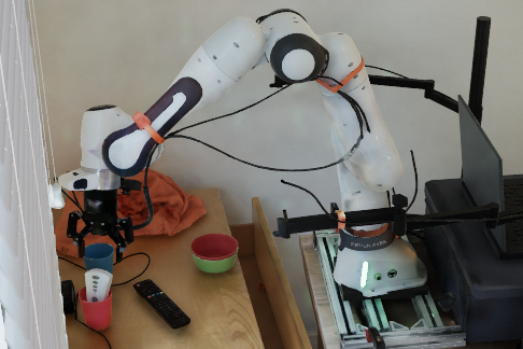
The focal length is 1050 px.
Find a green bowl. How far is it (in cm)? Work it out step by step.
Location: (210, 266)
Endpoints: (194, 263), (235, 259)
Apparent span = sqrt((235 - 194)**2 + (263 - 259)**2) = 41 px
Physical span ~ 10.1 cm
Depth = focal length * physical span / apparent span = 1050 * 10.1 / 41 = 258.7 cm
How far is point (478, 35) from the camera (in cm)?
258.9
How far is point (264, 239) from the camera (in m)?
2.89
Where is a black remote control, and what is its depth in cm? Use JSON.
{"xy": [154, 301], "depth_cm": 246.4}
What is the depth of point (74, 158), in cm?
296.2
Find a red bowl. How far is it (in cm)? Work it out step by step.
Location: (203, 243)
Endpoints: (190, 247), (237, 247)
Apparent span = 237 - 190 = 47 px
Physical span ~ 11.8 cm
Depth = focal length * physical span / apparent span = 1050 * 11.8 / 47 = 263.6 cm
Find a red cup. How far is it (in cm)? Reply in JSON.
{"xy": [94, 319], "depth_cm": 237.9}
